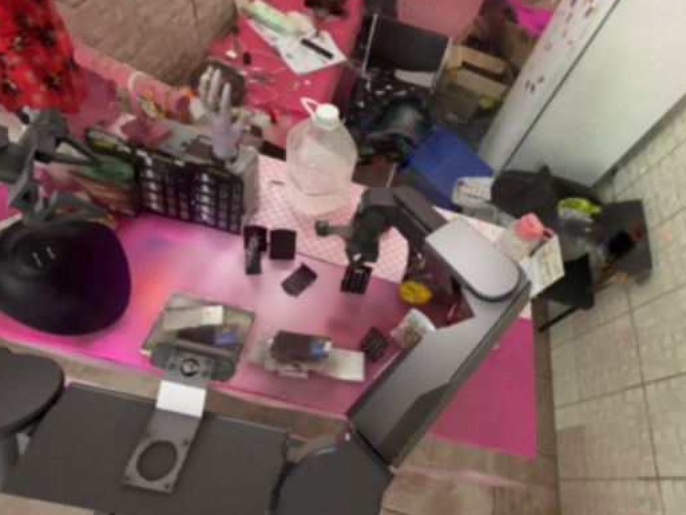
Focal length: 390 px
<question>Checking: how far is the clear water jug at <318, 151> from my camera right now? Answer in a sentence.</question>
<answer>Seen from the camera, the clear water jug at <318, 151> lies at a depth of 93.1cm.</answer>
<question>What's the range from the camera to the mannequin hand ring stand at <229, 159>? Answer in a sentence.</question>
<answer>The z-distance from the camera to the mannequin hand ring stand at <229, 159> is 94.0cm.</answer>
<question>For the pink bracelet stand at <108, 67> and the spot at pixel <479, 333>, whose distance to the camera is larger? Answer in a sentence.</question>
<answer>Of the pink bracelet stand at <108, 67> and the spot at pixel <479, 333>, the one farther from the camera is the pink bracelet stand at <108, 67>.</answer>
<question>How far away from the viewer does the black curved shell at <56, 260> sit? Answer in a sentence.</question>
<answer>The depth of the black curved shell at <56, 260> is 74.4cm.</answer>
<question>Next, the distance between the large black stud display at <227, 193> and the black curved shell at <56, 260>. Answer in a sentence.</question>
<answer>Going straight from the large black stud display at <227, 193> to the black curved shell at <56, 260> covers 34.9cm.</answer>
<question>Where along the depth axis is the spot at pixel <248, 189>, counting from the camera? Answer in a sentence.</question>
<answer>The camera sees the spot at pixel <248, 189> at a depth of 103.7cm.</answer>
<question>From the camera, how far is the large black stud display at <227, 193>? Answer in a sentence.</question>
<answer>The range from the camera to the large black stud display at <227, 193> is 96.9cm.</answer>
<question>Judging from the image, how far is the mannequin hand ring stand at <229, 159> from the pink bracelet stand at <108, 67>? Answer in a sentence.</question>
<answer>The distance from the mannequin hand ring stand at <229, 159> to the pink bracelet stand at <108, 67> is 28.1cm.</answer>
